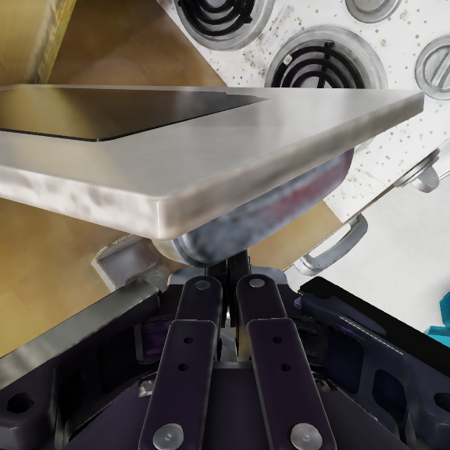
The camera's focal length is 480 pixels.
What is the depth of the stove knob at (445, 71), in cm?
38.6
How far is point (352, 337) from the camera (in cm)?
13.1
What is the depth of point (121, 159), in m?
0.117
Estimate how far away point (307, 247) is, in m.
0.473
